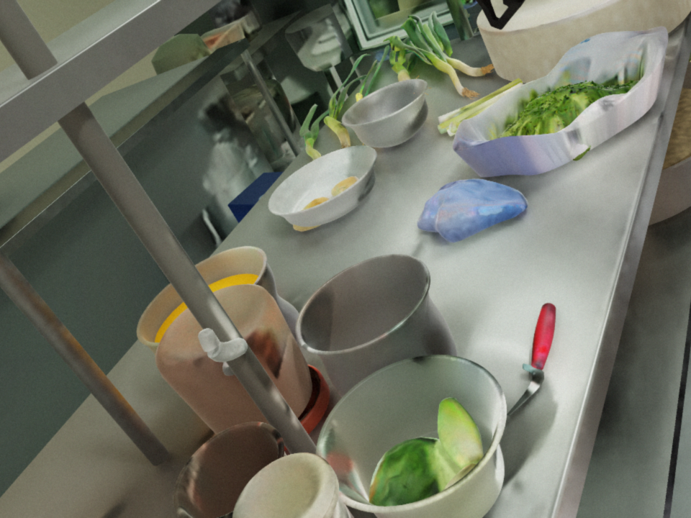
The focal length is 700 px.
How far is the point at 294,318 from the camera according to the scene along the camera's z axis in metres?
0.945

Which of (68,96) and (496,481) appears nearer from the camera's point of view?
(68,96)

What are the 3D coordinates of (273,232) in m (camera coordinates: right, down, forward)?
(-0.132, -0.049, 1.265)

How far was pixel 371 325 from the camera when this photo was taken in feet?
2.756

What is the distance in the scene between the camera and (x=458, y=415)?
0.616m

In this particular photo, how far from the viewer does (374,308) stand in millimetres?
829

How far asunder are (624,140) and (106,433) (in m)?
0.833

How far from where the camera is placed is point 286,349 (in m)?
0.749

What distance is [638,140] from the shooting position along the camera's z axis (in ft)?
3.204

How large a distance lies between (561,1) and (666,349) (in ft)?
2.029

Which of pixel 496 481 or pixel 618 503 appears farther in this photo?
pixel 618 503

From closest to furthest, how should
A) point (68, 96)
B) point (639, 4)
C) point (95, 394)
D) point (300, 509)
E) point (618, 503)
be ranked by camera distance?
1. point (68, 96)
2. point (300, 509)
3. point (95, 394)
4. point (618, 503)
5. point (639, 4)

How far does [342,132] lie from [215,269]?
21.57 inches

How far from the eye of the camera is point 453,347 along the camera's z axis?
0.752 meters

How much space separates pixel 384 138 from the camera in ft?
4.245

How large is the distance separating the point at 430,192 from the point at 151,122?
1748mm

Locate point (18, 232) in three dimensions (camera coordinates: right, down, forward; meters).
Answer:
(-1.014, -0.082, 2.120)
